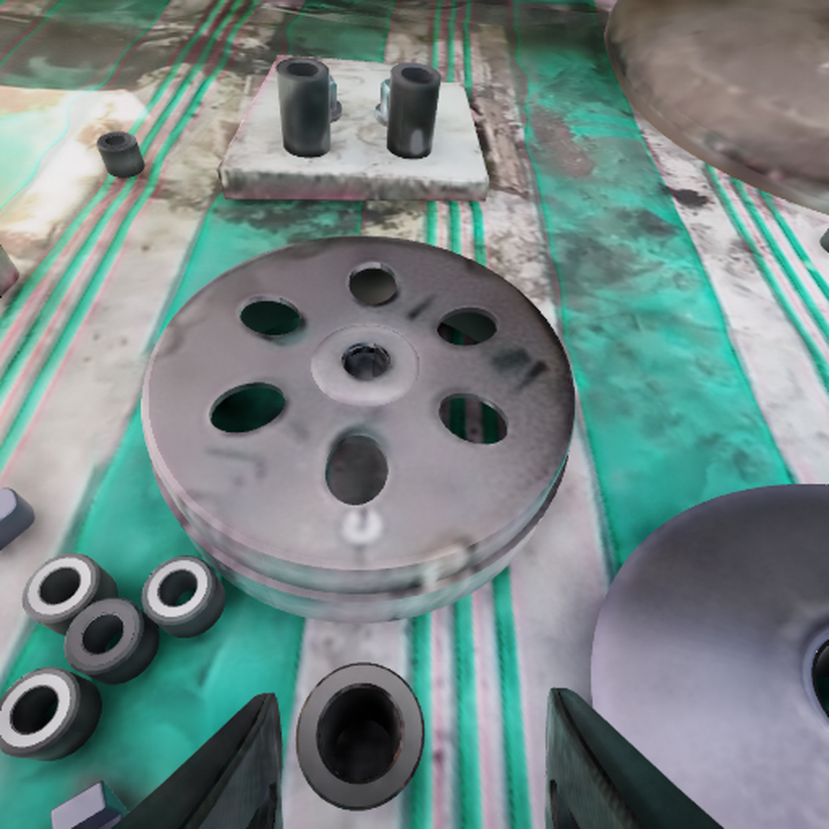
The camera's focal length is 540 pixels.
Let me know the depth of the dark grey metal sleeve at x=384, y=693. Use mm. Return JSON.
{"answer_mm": 106}
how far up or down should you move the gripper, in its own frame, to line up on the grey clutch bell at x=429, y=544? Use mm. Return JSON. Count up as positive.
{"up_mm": 3}
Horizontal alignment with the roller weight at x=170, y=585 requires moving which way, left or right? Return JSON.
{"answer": "left"}
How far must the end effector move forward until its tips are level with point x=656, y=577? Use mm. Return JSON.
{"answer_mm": 59}
